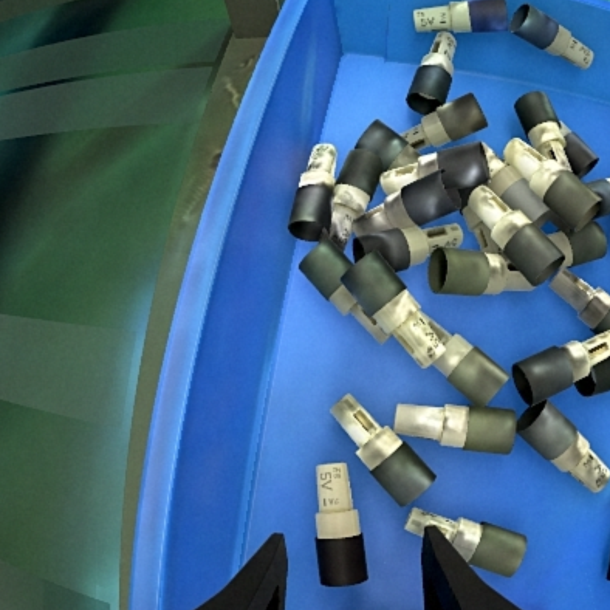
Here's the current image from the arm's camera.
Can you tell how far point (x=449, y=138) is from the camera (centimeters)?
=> Around 23.7 centimeters.
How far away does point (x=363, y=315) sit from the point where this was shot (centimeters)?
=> Around 21.9 centimeters.
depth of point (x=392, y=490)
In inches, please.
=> Around 7.5 inches.
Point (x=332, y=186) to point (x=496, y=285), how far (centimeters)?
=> Around 10.0 centimeters.
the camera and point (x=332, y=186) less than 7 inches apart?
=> No.
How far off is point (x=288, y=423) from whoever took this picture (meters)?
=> Around 0.223 meters.
